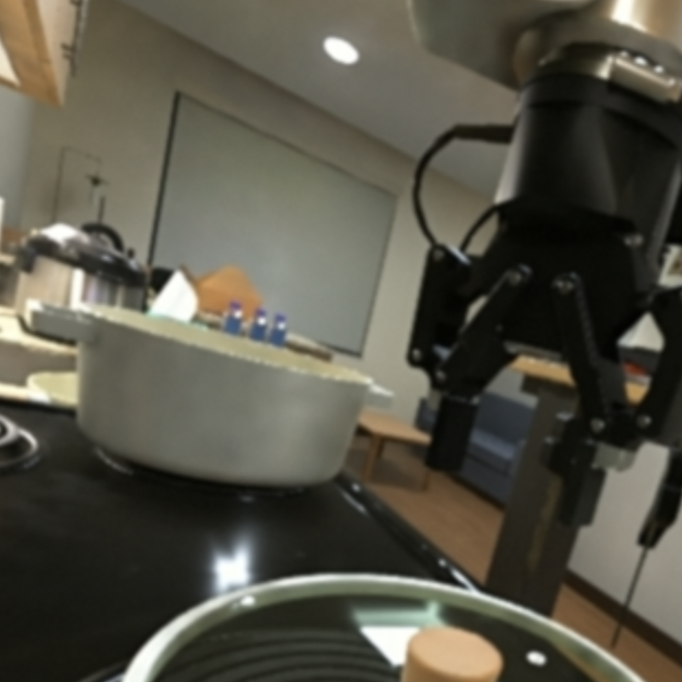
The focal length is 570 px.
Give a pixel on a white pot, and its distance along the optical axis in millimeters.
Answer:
(268,404), 510 millimeters

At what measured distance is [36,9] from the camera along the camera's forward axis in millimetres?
1380

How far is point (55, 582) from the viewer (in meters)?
0.338

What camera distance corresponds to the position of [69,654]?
0.272m

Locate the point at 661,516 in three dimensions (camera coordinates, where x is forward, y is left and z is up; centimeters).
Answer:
(41.8, -27.9, -15.0)

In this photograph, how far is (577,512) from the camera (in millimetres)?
208

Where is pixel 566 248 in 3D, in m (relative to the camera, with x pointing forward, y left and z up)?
(0.235, -0.098, 0.036)

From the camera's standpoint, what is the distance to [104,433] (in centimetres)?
53.9

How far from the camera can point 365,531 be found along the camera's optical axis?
499 mm

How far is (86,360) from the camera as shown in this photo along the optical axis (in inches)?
21.84

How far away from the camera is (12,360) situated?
157.0 centimetres
